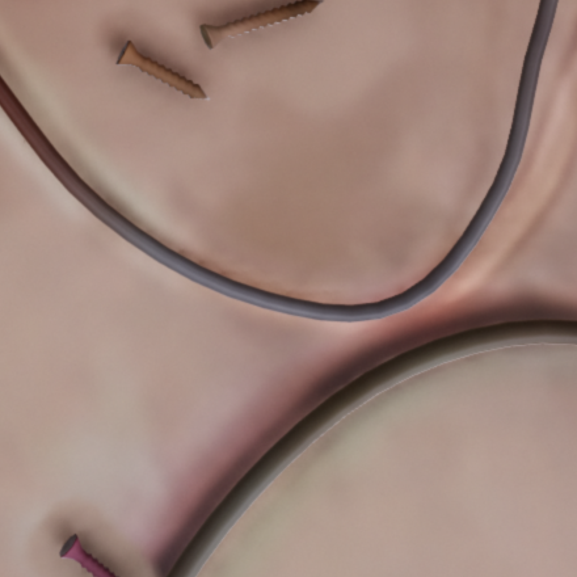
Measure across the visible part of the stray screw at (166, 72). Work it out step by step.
Real span ≈ 2.0 cm
Opposite edges: (120, 51), (201, 88)
Apparent span = sqrt((201 - 120)^2 + (88 - 51)^2) = 89 px
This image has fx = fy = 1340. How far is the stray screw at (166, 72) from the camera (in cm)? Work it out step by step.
Distance = focal length * real span / apparent span = 1340 * 2.0 / 89 = 30.1 cm
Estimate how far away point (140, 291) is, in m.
0.298
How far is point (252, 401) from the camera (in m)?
0.304
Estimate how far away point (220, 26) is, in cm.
29.2
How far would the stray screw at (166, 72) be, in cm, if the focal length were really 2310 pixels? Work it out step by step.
Distance = focal length * real span / apparent span = 2310 * 2.0 / 89 = 51.9 cm
